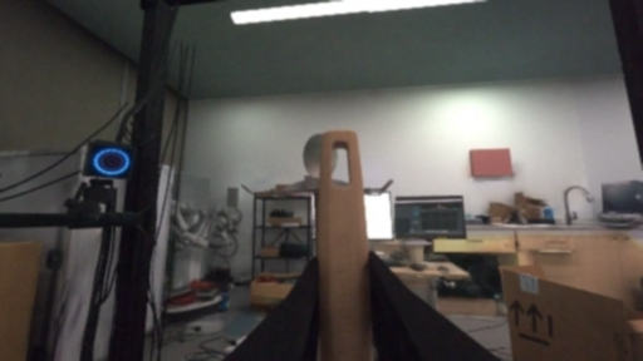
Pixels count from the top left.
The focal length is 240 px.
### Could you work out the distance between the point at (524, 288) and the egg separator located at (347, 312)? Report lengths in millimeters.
1724 mm.

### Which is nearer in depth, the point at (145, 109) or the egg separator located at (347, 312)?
The egg separator located at (347, 312).

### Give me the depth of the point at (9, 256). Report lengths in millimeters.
1060 mm.

